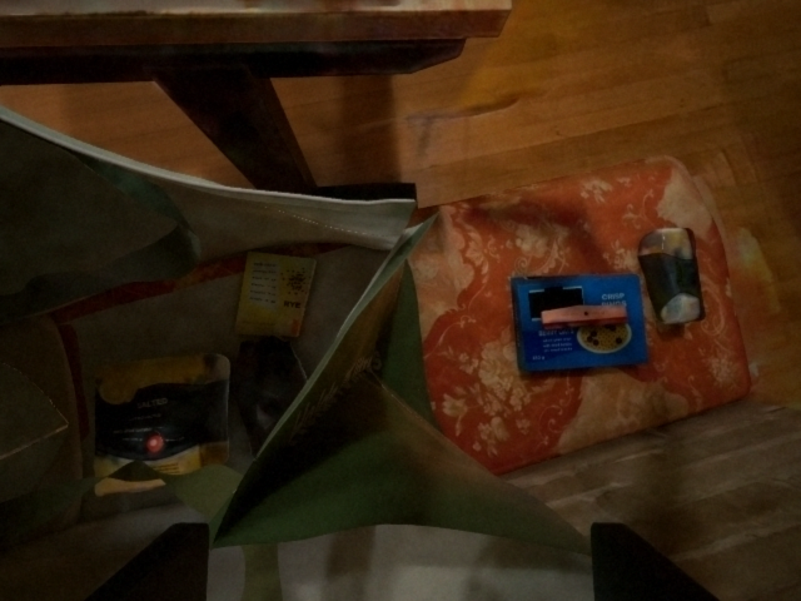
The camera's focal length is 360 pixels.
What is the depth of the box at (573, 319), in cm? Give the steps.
True size ≈ 20.0 cm
Opposite edges: (514, 324), (643, 315)
Size in the image = √((643 − 514)² + (324 − 315)²) = 129 px
Depth = focal length × true size / size in the image = 360 × 20.0 / 129 = 55.8 cm
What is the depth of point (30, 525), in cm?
22.0
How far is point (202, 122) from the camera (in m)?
0.43
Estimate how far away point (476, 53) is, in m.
1.05
